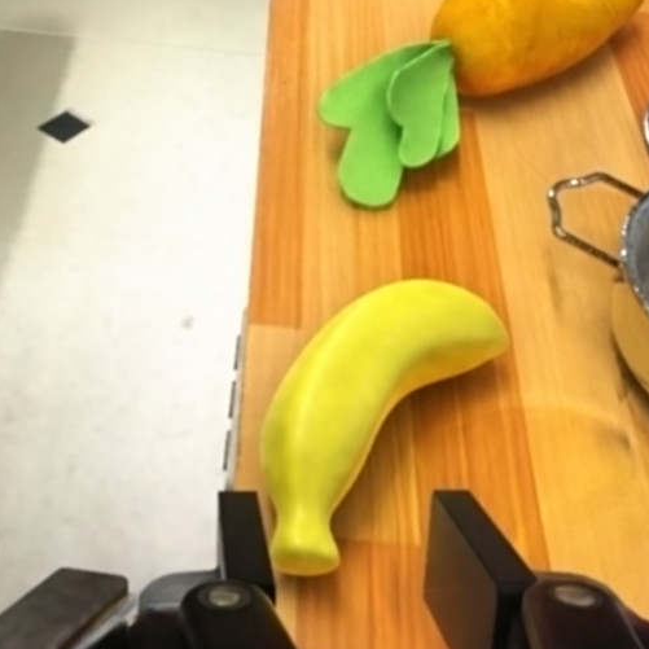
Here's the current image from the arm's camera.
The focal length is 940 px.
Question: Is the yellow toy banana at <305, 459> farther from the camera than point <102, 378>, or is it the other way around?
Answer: Point <102, 378>.

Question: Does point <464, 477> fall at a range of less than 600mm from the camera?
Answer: Yep.

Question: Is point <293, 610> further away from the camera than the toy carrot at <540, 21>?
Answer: Nope.

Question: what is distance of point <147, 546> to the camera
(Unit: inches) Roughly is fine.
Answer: Around 34in.

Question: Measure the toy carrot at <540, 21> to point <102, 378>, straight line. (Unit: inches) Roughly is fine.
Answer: Around 29in.

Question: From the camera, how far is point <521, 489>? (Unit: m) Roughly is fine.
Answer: Around 0.25m.

